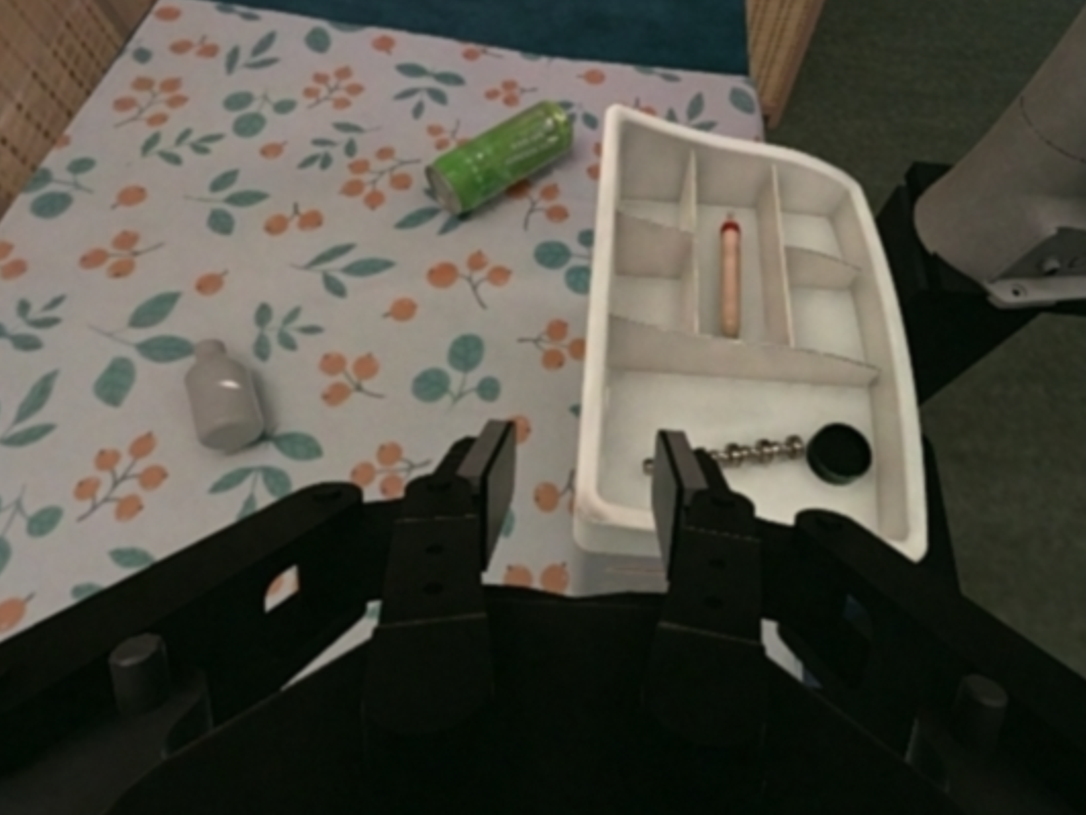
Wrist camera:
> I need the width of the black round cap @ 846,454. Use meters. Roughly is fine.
0.03
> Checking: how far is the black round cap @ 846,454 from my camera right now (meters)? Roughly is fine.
0.29
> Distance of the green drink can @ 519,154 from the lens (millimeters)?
579
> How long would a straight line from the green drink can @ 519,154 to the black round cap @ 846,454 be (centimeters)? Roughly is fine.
44
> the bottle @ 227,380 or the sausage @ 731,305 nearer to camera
sausage
